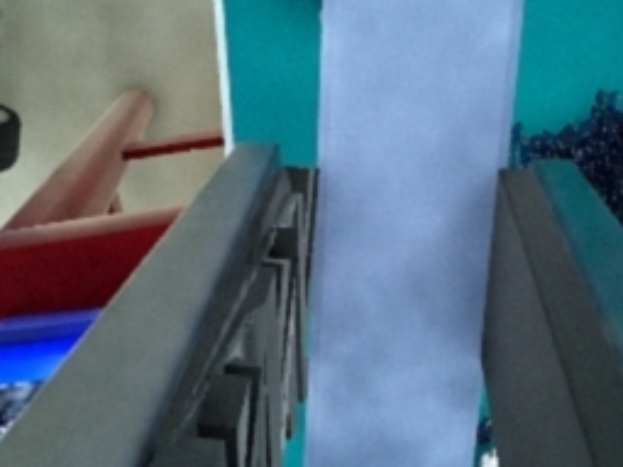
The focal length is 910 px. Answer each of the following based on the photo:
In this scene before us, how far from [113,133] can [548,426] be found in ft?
2.419

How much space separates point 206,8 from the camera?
93.0 cm

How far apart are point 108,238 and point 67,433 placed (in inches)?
17.36

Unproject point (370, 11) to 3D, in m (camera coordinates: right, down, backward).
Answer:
(0.005, -0.019, -0.076)

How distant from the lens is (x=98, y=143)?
2.382 ft

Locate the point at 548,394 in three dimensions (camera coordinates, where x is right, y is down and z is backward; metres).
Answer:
(0.014, 0.009, -0.051)

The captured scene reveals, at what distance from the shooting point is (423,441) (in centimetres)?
9.0

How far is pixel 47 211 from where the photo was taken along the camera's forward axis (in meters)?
0.556

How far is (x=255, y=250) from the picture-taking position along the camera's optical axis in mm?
61

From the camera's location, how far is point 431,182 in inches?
3.18

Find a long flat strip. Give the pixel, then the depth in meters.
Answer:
[404, 162], 0.080 meters

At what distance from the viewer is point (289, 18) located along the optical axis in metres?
0.177

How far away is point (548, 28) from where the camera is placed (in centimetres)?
17.9
